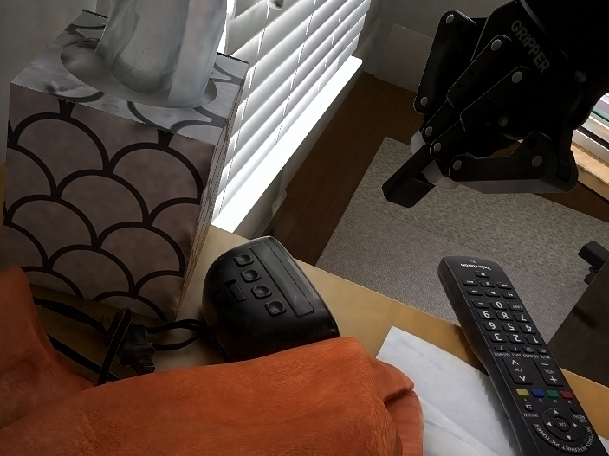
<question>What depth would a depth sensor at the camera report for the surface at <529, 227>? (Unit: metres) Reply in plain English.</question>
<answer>The distance between the lens and the surface at <529, 227> is 2.261 m.</answer>
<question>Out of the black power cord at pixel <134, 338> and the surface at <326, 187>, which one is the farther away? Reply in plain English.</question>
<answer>Of the two, the black power cord at pixel <134, 338> and the surface at <326, 187>, the farther is the surface at <326, 187>.</answer>
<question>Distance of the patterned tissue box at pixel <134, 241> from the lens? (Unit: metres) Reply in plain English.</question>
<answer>The patterned tissue box at pixel <134, 241> lies at roughly 0.442 m from the camera.</answer>
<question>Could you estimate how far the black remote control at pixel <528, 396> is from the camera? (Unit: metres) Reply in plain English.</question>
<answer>From the lens, the black remote control at pixel <528, 396> is about 0.474 m away.</answer>
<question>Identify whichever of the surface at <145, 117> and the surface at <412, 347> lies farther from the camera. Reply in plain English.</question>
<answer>Out of the surface at <145, 117> and the surface at <412, 347>, the one further from the camera is the surface at <412, 347>.</answer>
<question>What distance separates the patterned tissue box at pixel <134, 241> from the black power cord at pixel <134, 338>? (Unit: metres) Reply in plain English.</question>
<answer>Measured in 3D, the distance from the patterned tissue box at pixel <134, 241> to the black power cord at pixel <134, 338> is 0.055 m.</answer>
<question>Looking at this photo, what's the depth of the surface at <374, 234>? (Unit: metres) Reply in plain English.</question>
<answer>The range from the camera to the surface at <374, 234> is 2.024 m.</answer>
